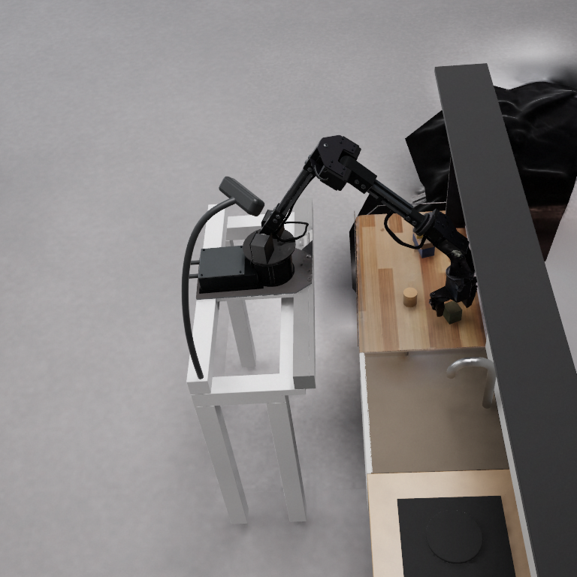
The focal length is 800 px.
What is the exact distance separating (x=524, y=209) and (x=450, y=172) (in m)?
0.46

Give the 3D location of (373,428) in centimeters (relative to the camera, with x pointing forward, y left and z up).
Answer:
(142.3, -15.1, -25.0)

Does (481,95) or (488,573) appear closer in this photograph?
(488,573)

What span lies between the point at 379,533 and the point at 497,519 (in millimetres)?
191

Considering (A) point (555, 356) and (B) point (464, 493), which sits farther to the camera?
(B) point (464, 493)

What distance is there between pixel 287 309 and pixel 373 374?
24.9 centimetres

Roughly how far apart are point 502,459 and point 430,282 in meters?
0.42

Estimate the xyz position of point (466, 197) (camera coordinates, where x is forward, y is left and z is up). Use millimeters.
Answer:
(1213, -270, 138)

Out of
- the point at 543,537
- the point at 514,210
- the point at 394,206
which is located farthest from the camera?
the point at 394,206

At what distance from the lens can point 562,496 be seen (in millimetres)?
873

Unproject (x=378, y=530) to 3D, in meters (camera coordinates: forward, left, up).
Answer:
(1.292, -0.145, -0.392)

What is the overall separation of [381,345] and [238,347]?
2.250 feet

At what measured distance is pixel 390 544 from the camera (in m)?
1.27

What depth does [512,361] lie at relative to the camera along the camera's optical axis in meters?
1.00

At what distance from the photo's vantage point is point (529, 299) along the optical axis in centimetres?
106.7

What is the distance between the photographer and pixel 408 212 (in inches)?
55.36

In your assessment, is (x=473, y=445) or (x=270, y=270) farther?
(x=270, y=270)

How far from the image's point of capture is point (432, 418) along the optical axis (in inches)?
56.21

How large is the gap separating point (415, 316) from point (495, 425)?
11.17 inches

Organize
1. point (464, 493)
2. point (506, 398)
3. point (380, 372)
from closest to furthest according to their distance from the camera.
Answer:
point (506, 398)
point (464, 493)
point (380, 372)

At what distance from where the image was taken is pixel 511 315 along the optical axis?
1050 millimetres

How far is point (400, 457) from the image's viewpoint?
4.527 feet

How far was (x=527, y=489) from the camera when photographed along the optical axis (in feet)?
2.89
